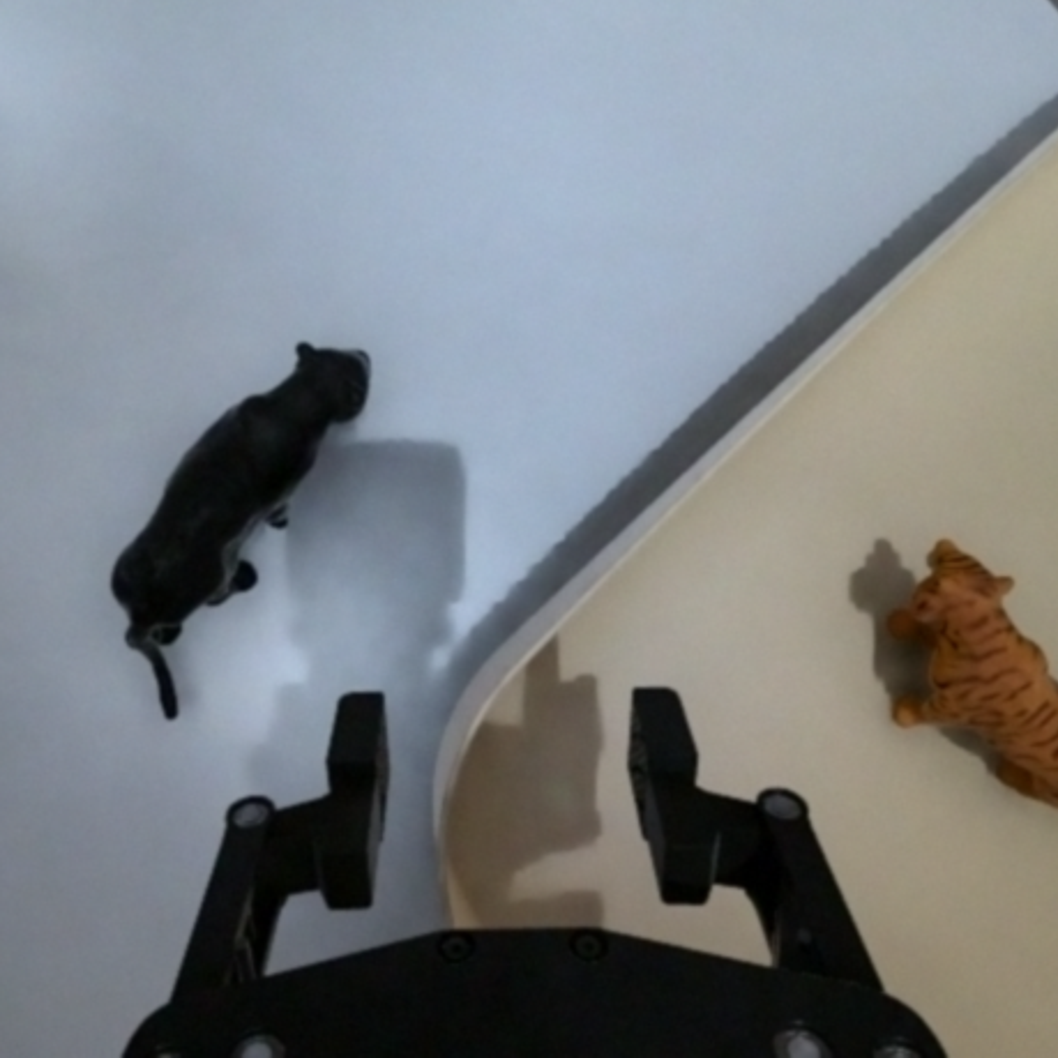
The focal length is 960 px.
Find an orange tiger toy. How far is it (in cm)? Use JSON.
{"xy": [1001, 678], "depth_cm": 23.8}
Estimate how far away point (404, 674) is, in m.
0.27
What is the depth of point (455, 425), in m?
0.28
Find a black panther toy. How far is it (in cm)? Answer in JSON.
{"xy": [208, 505], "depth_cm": 22.0}
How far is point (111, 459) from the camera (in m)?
0.27
